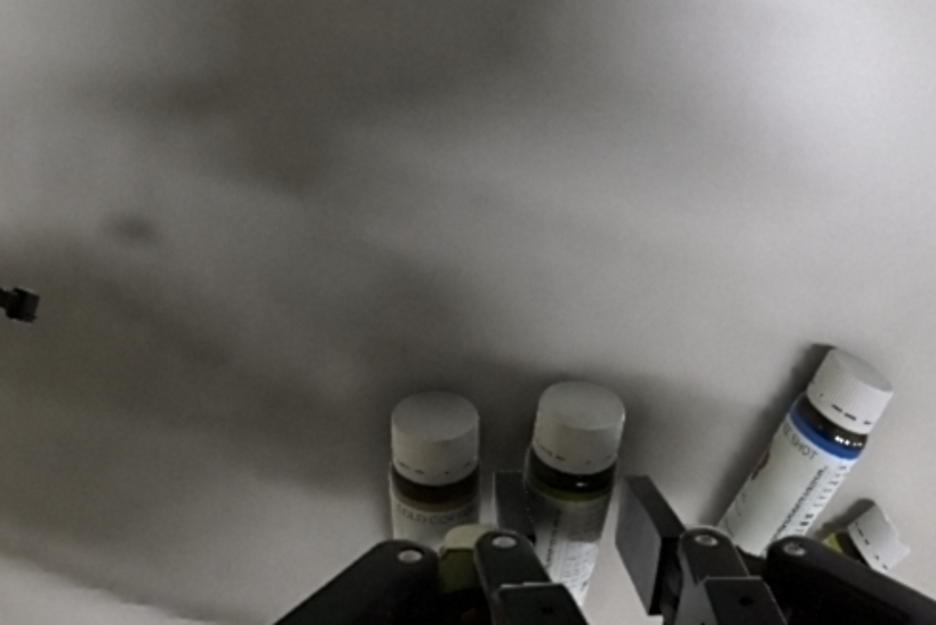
From the hand's current position, pixel [300, 597] is to the left.
In this image, pixel [125, 522] sits on the gripper's left.
The alignment correction needed for pixel [866, 455] in the tool frame is 10.2 cm right and 0.6 cm up.
Depth-wise, along the approach, pixel [866, 455] lies in front of the fingers by 1.2 cm.
Counting only the direction the gripper points, pixel [300, 597] is ahead of the jaw tips by 3.3 cm.
The range from the camera to pixel [125, 522] is 19.5 cm.
